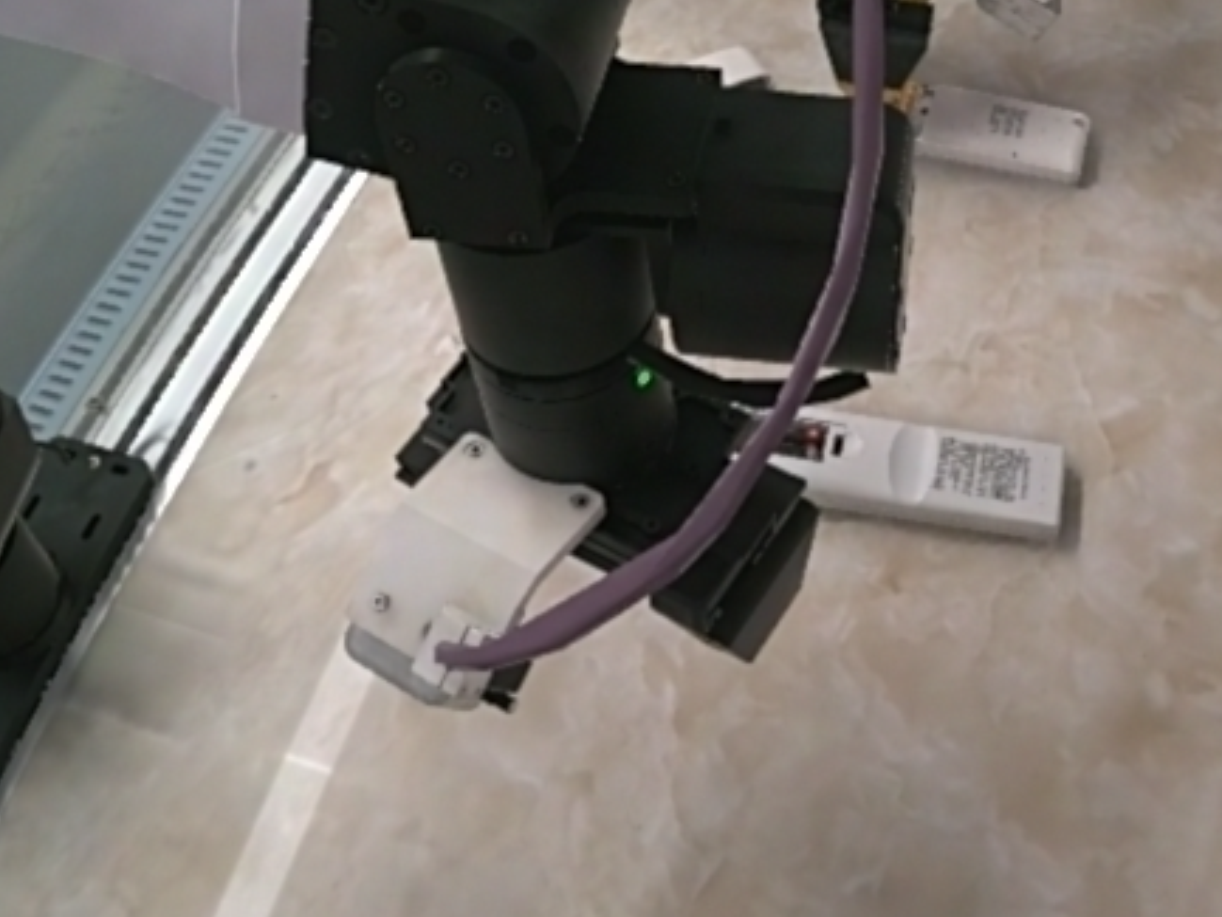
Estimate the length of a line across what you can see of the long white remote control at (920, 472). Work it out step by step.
Physical size ≈ 11.7 cm
Edges: (816, 456), (1060, 494)
Apparent size = √((1060 − 816)² + (494 − 456)²) = 247 px
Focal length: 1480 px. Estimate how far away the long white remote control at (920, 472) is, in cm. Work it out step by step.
Distance from the camera = focal length × physical size / apparent size = 1480 × 11.7 / 247 = 70.1 cm
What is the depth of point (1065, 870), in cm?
59.2
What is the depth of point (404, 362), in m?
0.746
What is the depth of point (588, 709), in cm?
63.2
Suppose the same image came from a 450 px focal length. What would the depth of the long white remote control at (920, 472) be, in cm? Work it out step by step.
Distance from the camera = focal length × physical size / apparent size = 450 × 11.7 / 247 = 21.3 cm
